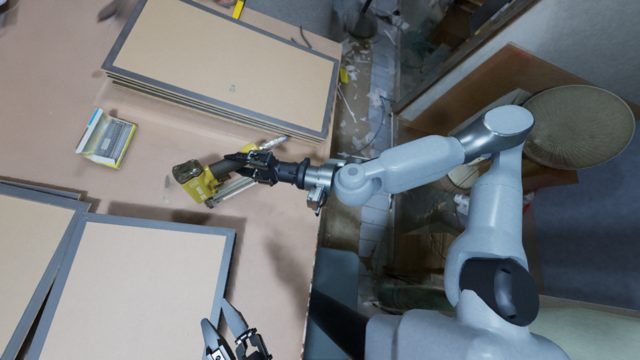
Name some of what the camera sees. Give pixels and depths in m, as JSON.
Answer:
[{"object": "yellow black nail gun", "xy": [199, 182], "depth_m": 0.552}]

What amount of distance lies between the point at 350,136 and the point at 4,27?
1.709 m

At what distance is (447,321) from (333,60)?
77.1 cm

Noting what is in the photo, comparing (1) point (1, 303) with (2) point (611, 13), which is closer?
(1) point (1, 303)

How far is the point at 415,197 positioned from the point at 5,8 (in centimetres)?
220.1

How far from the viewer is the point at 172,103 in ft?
2.253

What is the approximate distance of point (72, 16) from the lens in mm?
681

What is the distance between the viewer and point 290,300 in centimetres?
68.0

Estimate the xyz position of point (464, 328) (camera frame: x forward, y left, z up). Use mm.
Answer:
(390, -228, -235)

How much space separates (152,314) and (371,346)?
489mm

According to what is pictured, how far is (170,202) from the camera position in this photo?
64.6 cm

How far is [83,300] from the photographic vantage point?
0.467 meters

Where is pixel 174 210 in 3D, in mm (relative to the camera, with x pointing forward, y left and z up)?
(644, 379, -80)

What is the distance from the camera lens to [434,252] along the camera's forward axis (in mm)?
1513

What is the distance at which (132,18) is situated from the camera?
2.107 ft

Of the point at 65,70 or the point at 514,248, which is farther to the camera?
the point at 65,70

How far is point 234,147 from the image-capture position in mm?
734

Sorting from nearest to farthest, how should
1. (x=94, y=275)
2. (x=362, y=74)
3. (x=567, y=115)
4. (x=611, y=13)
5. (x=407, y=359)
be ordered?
1. (x=407, y=359)
2. (x=94, y=275)
3. (x=611, y=13)
4. (x=567, y=115)
5. (x=362, y=74)
